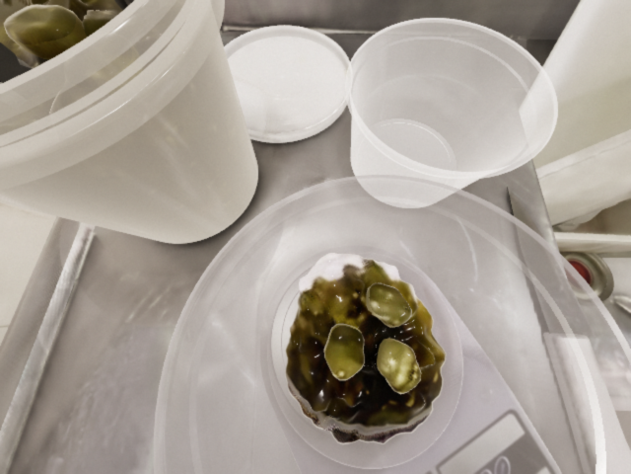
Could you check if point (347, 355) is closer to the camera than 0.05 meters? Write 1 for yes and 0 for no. 0
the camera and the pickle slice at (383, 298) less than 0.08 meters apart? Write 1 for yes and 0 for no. 0
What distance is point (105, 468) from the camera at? 0.172 meters
